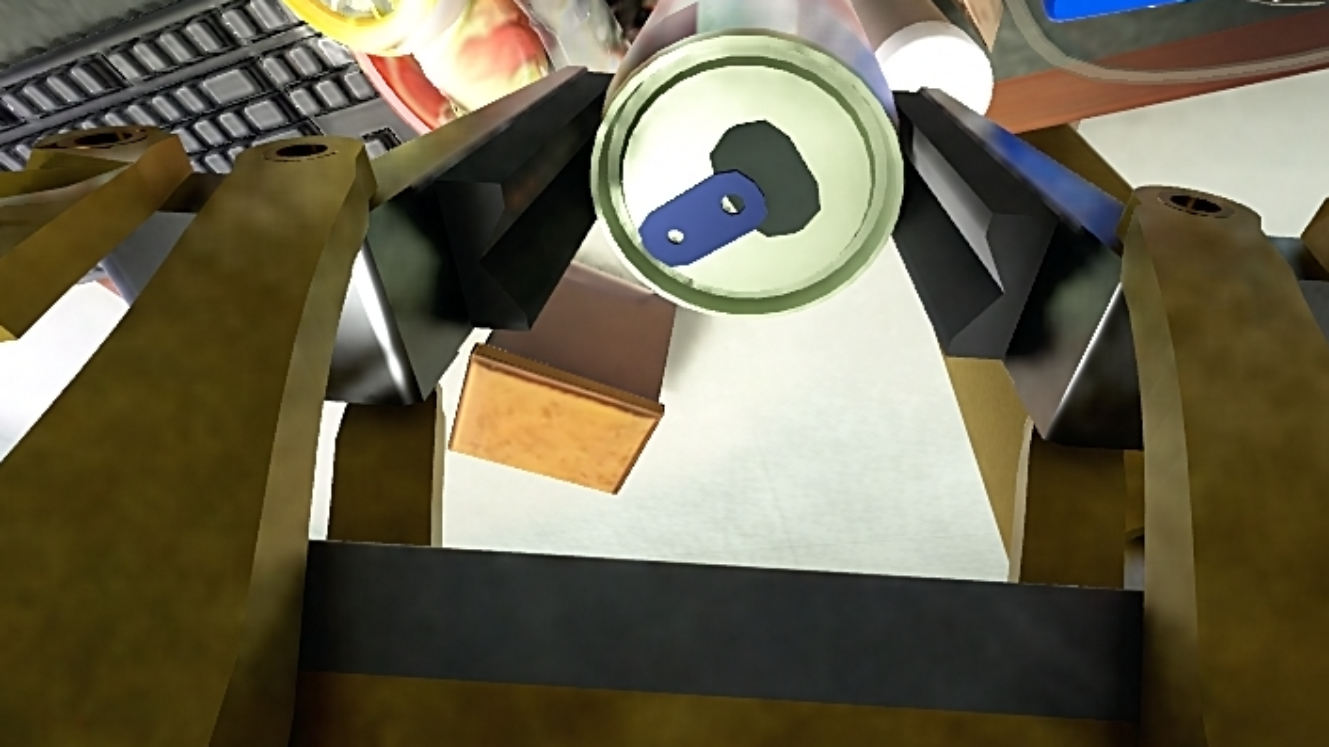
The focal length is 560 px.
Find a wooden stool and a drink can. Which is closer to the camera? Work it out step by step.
Wooden stool: at (605, 388), depth ≈ 91.0 cm
Drink can: at (725, 211), depth ≈ 10.1 cm
Comparison: 10.1 < 91.0
Closer: drink can
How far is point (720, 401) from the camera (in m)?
1.382
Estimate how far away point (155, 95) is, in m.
0.332
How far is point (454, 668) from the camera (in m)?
0.020
